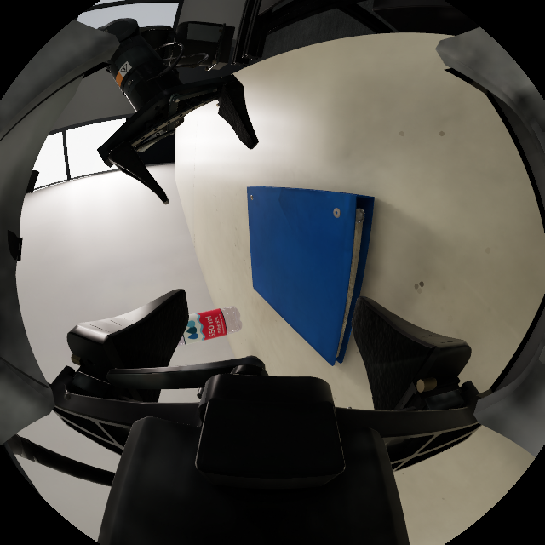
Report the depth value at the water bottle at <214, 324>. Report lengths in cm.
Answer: 44.3cm
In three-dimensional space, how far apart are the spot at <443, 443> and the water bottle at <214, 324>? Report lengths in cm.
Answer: 44.2cm
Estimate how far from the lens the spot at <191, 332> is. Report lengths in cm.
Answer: 42.1cm
